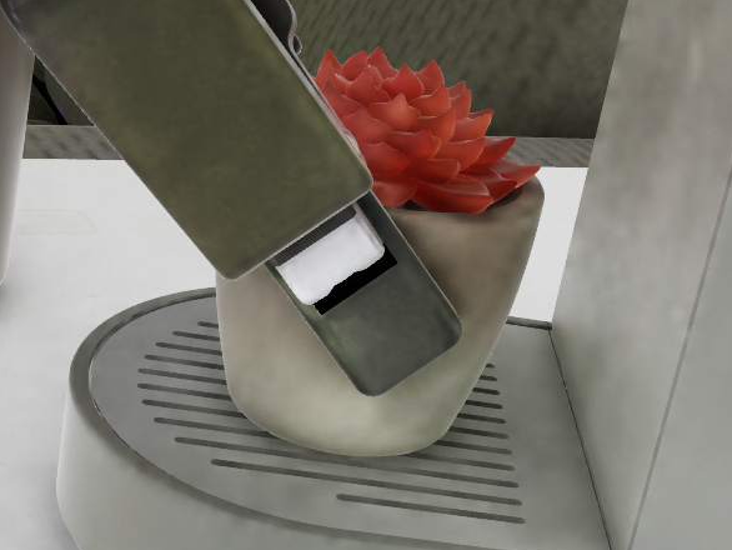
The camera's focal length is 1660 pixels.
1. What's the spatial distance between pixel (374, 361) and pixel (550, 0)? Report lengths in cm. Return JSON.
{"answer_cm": 53.7}
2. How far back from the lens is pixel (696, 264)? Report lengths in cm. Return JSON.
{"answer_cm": 27.1}
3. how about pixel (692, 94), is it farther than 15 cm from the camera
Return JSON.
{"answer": true}
